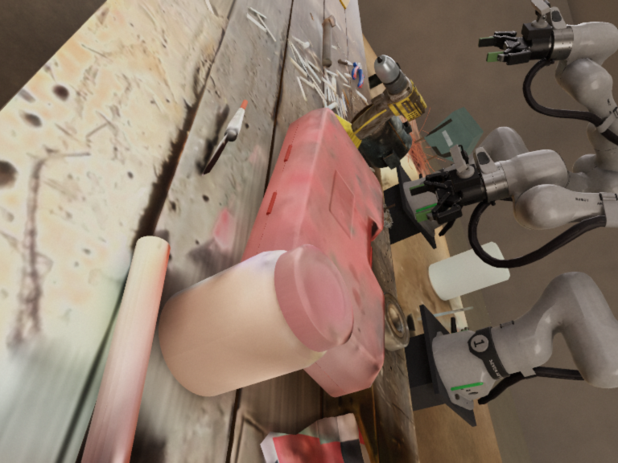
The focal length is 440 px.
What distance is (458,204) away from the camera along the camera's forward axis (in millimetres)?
1051

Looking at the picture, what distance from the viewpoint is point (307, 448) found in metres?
0.521

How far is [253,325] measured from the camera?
0.366m

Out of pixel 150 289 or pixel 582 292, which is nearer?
pixel 150 289

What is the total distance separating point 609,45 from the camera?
3.752ft

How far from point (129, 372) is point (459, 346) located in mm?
880

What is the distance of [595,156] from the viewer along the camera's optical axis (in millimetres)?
1429

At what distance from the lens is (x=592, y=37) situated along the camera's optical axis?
113.5 centimetres

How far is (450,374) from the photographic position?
1042 millimetres

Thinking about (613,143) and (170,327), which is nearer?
(170,327)

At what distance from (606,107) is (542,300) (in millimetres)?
583

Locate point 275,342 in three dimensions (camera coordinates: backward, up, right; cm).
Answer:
(-36.6, -9.1, -2.7)

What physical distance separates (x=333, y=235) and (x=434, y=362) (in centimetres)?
59.5

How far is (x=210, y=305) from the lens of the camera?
0.393 metres

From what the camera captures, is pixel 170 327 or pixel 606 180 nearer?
pixel 170 327

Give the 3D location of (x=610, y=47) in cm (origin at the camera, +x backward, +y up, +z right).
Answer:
(-114.7, 48.2, 78.7)

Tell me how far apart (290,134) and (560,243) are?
592mm
